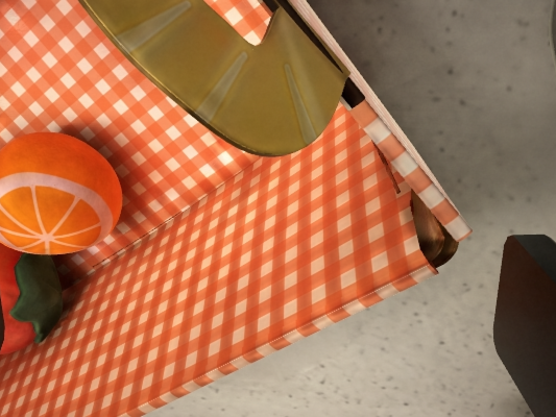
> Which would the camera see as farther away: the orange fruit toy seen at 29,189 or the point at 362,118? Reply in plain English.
Given the orange fruit toy seen at 29,189 and the point at 362,118, the farther one from the lens is the orange fruit toy seen at 29,189.
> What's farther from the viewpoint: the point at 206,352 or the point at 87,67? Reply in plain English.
Out of the point at 206,352 and the point at 87,67, the one further from the camera is the point at 87,67.
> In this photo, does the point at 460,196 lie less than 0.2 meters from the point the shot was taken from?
no
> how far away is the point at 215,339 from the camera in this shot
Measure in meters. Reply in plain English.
The point at 215,339 appears at a camera distance of 0.215 meters.
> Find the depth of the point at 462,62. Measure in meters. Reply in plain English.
The point at 462,62 sits 0.242 meters from the camera.
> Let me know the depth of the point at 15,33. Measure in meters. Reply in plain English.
Seen from the camera, the point at 15,33 lies at a depth of 0.265 meters.
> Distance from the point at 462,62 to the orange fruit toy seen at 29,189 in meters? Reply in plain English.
The actual distance between the orange fruit toy seen at 29,189 and the point at 462,62 is close to 0.163 meters.
